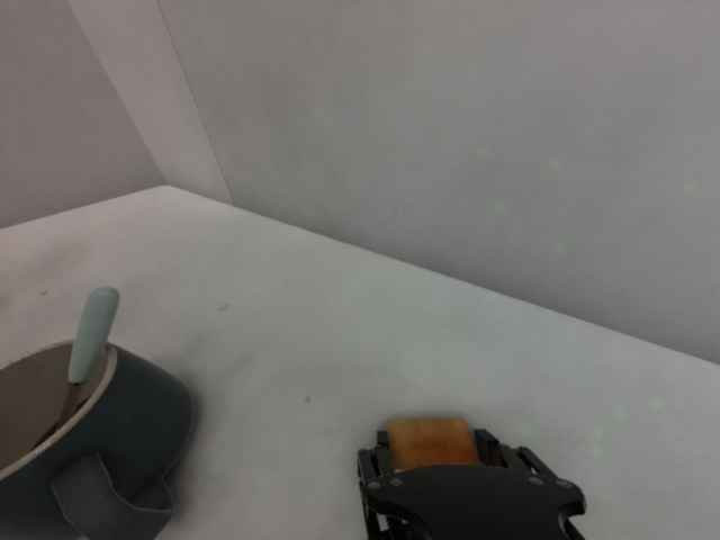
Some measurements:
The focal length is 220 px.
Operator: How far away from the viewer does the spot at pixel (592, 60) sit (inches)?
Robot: Close to 6.2 inches.
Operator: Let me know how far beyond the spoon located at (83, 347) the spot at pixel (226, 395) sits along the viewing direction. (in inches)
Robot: The spot at pixel (226, 395) is 2.8 inches farther back.
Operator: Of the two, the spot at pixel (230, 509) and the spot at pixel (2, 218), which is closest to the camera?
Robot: Looks like the spot at pixel (230, 509).
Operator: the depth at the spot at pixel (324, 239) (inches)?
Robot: I'd say 15.3 inches.
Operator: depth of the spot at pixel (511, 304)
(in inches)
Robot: That's 10.7 inches.
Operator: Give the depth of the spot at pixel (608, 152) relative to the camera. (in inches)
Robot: Around 7.0 inches.
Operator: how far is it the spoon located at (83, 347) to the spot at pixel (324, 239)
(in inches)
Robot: ~11.7 inches
